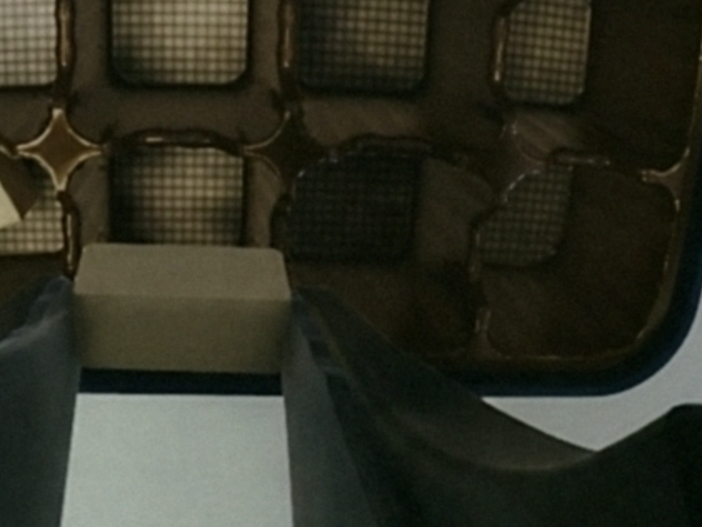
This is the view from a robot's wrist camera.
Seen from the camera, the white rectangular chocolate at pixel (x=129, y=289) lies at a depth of 136 millimetres.
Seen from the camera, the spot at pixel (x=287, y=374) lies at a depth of 142 millimetres.
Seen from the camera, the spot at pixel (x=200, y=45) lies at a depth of 198 millimetres.
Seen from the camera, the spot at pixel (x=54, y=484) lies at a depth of 120 millimetres.
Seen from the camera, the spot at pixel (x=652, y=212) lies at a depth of 189 millimetres.
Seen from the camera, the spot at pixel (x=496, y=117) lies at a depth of 170 millimetres.
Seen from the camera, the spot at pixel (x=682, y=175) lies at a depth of 177 millimetres.
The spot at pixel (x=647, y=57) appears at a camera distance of 188 millimetres.
